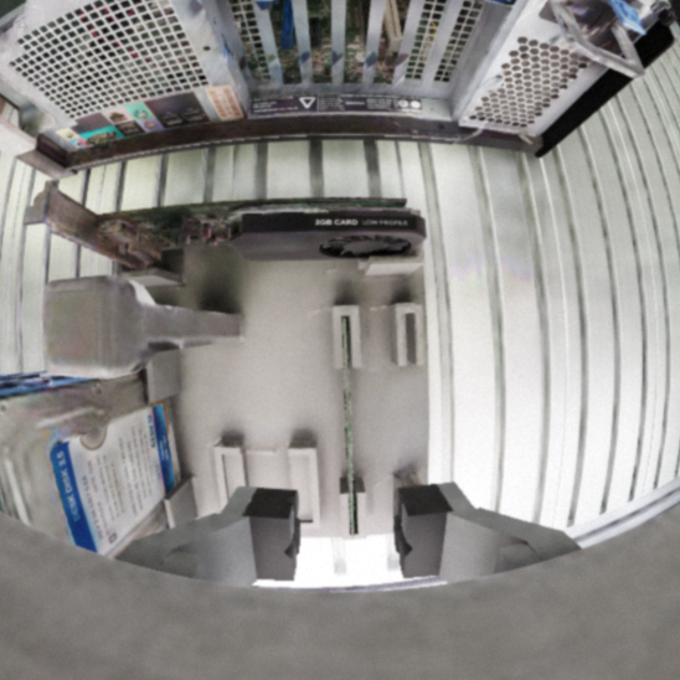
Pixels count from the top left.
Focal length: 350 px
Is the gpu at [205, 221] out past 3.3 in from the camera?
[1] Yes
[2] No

1

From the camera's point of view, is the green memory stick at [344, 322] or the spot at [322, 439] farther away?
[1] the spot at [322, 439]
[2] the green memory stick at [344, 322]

1

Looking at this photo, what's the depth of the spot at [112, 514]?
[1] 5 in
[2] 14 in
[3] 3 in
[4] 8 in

1

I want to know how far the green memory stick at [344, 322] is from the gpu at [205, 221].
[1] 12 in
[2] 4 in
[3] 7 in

2

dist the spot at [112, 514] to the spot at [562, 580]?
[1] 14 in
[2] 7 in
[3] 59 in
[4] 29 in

2

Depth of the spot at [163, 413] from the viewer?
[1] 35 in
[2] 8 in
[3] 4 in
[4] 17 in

2

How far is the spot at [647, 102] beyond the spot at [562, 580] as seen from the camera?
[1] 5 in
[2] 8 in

2

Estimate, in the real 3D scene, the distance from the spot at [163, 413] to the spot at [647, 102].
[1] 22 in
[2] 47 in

1

